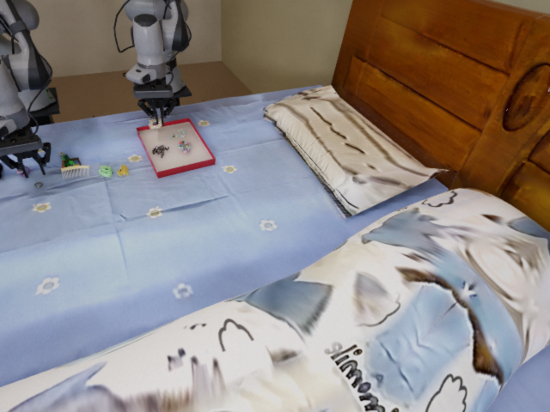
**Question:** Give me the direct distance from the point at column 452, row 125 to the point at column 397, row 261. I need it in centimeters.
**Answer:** approx. 68.8 centimetres

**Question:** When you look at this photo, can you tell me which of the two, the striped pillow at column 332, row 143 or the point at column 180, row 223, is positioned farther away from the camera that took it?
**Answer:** the striped pillow at column 332, row 143

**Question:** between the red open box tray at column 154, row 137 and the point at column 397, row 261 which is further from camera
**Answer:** the red open box tray at column 154, row 137

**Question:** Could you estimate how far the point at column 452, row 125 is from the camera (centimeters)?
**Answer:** approx. 128.5 centimetres

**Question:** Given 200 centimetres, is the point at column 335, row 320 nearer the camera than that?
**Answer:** yes

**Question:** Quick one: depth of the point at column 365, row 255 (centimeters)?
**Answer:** approx. 86.5 centimetres

